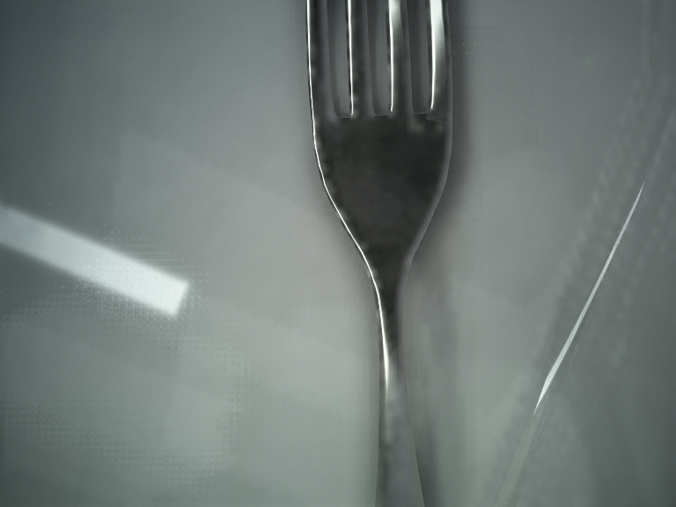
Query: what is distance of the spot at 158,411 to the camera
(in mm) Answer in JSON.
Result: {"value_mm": 152}
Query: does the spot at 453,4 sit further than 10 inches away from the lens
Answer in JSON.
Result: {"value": false}
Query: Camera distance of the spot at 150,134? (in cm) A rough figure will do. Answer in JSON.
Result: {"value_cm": 13}
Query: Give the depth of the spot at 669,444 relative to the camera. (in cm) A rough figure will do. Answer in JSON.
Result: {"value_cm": 12}
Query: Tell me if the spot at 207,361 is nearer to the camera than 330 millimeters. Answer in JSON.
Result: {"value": true}
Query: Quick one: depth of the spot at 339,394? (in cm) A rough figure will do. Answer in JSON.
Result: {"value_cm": 15}
